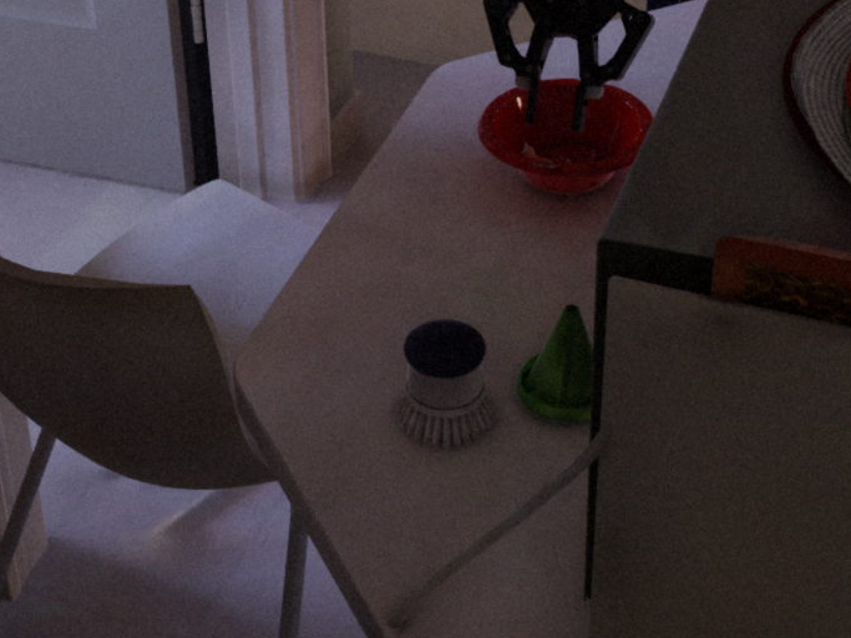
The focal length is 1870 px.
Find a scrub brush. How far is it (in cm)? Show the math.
Location: (437, 352)
Edge pixels: (442, 438), (455, 320)
Span in pixels = √((455 - 442)² + (438 - 320)²) = 119 px
True span ≈ 8.5 cm
Depth = focal length × true span / span in pixels = 1870 × 8.5 / 119 = 133.6 cm
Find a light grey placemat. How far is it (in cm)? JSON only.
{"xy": [824, 80], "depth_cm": 111.6}
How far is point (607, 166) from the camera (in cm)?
152.8
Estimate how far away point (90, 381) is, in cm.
149.4
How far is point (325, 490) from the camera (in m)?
1.295
